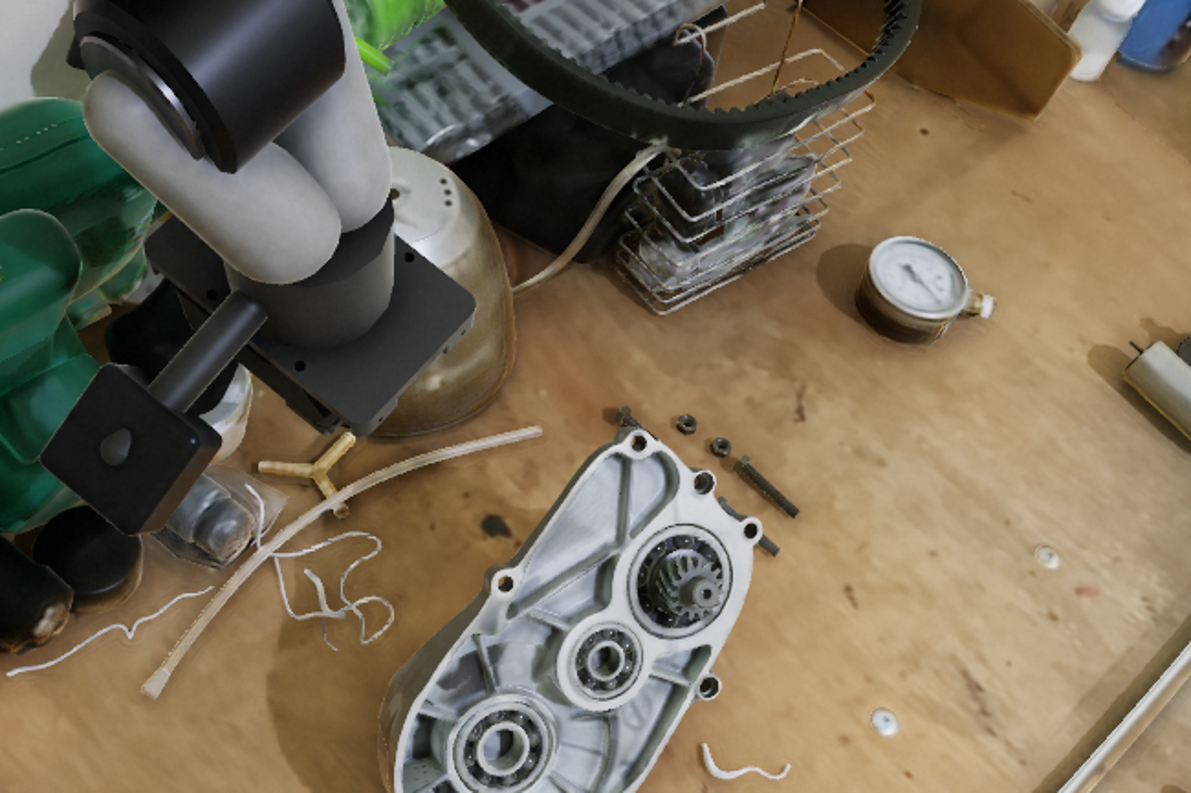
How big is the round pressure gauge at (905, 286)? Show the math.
True span ≈ 5.9 cm
Edge pixels: (870, 254), (947, 325)
Span in the image = √((947 - 870)² + (325 - 254)²) = 105 px
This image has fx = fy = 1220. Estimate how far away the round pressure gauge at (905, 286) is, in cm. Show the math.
Depth = focal length · true span / span in the image = 1220 · 5.9 / 105 = 68.6 cm
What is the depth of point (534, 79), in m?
0.573
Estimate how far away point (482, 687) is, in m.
0.494
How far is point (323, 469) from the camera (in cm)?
59.2
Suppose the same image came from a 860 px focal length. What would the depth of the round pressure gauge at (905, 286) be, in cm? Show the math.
Depth = focal length · true span / span in the image = 860 · 5.9 / 105 = 48.3 cm
